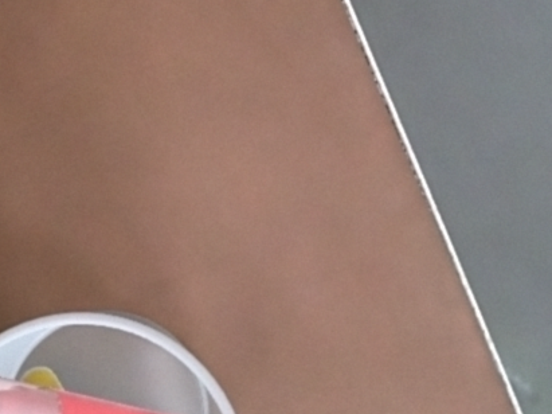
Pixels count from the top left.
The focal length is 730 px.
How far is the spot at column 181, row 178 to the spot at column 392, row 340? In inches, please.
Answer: 4.2 in
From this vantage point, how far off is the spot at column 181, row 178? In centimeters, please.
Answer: 29.6 cm
